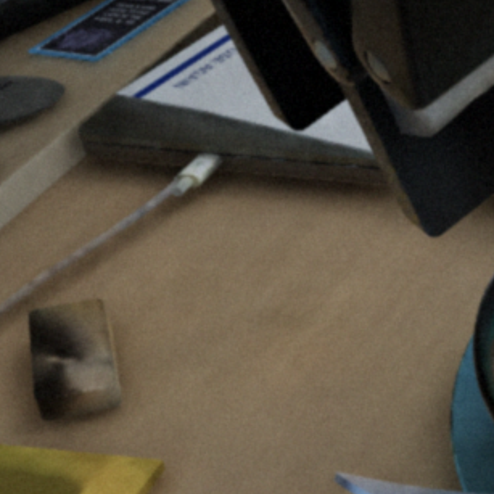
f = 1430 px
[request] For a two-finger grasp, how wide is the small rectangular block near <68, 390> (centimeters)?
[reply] Around 3.0 cm
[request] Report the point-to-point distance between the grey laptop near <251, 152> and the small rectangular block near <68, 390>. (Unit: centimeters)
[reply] Around 16.1 cm
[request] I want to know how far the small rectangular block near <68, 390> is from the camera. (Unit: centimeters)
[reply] Around 49.9 cm
